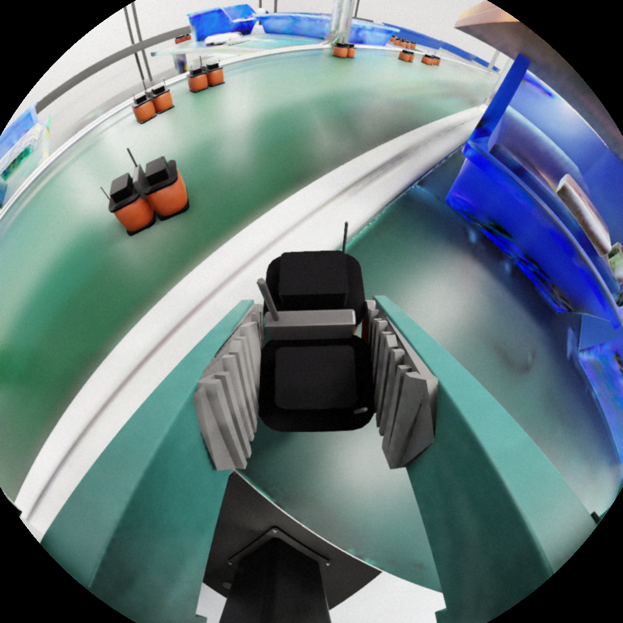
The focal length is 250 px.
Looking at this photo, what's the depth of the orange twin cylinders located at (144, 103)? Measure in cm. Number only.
17.7
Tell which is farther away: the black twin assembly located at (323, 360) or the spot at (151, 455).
black twin assembly located at (323, 360)
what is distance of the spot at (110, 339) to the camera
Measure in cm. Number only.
11.6
